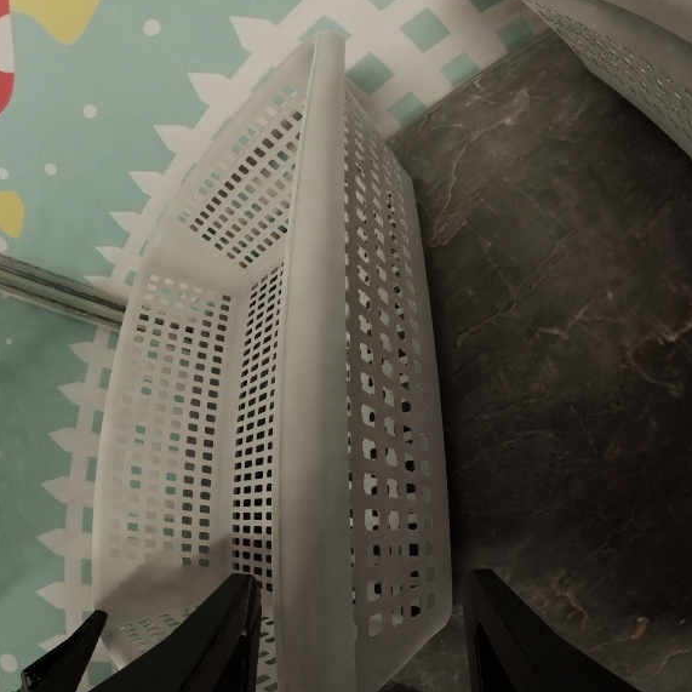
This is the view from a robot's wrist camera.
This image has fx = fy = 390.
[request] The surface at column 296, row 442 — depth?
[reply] It's roughly 7.2 cm from the lens.
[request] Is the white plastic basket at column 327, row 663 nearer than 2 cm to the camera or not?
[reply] No
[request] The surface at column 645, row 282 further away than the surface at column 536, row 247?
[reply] No
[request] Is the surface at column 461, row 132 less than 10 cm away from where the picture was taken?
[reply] No
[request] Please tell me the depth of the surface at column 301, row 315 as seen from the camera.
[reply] I'd estimate 8.4 cm.
